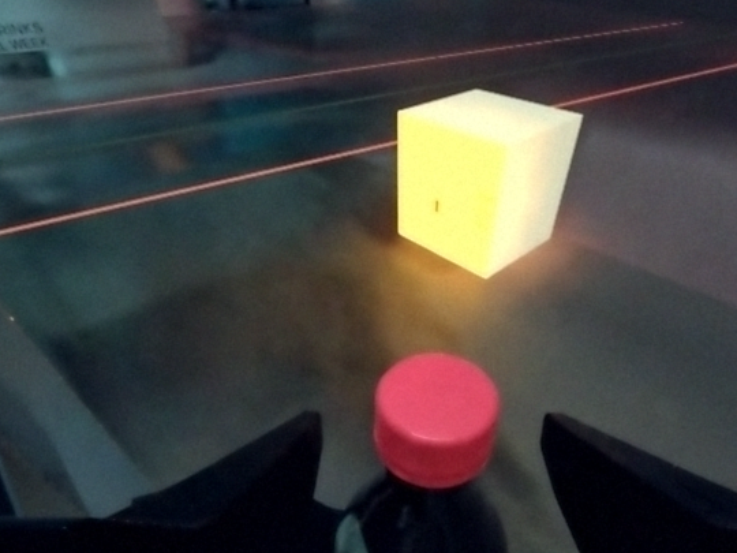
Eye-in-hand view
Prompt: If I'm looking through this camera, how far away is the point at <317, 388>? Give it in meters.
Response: The z-distance from the camera to the point at <317, 388> is 1.535 m.

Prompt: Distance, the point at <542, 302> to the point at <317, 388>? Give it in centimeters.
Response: The segment joining the point at <542, 302> and the point at <317, 388> has a length of 108.1 cm.

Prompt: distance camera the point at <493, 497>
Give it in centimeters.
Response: Along the camera's viewing axis, the point at <493, 497> is 111.7 cm out.

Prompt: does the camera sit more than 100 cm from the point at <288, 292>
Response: yes

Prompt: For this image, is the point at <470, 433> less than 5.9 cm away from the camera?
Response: no

